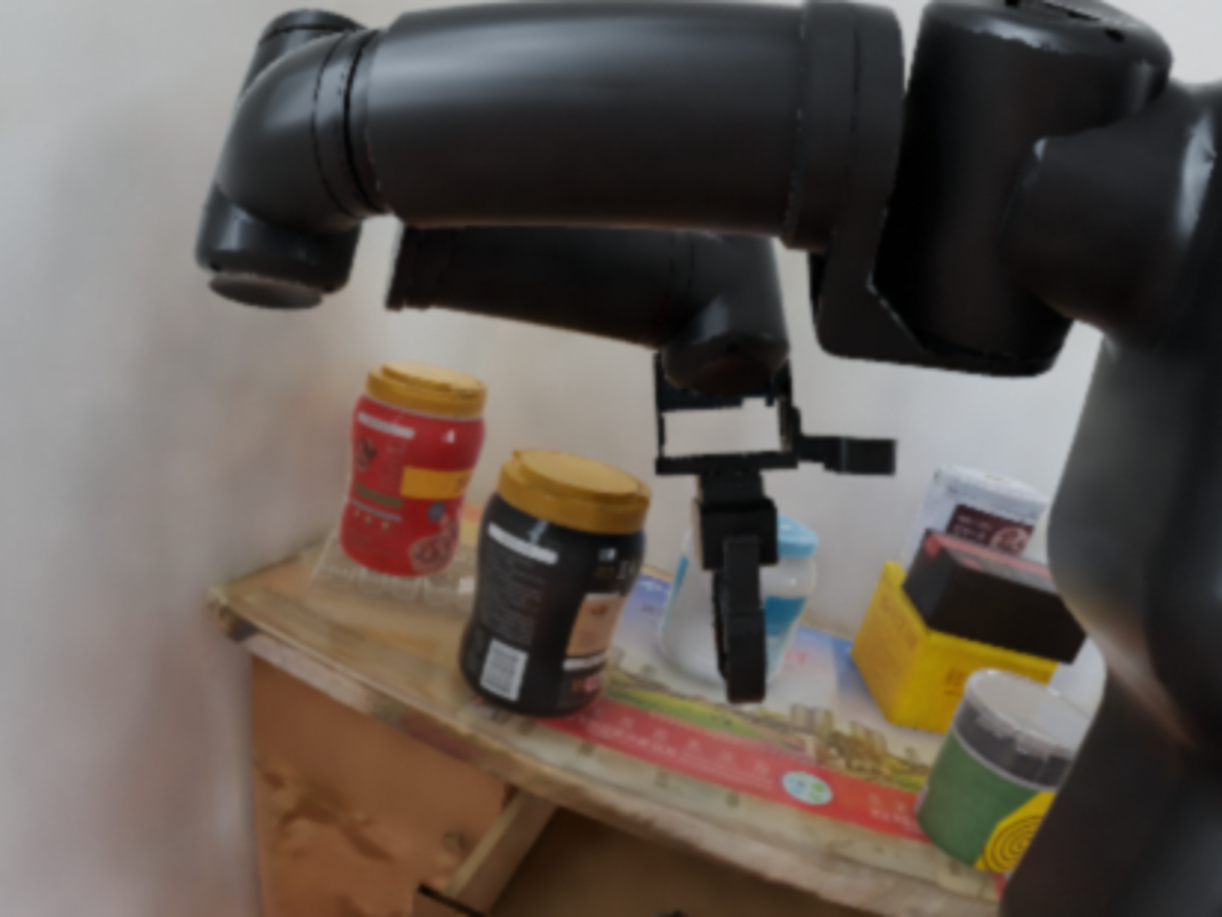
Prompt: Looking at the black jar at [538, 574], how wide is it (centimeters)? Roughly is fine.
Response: 12

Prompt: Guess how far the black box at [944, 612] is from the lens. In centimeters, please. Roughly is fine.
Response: 70

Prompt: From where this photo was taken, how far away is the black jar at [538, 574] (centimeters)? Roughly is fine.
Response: 53

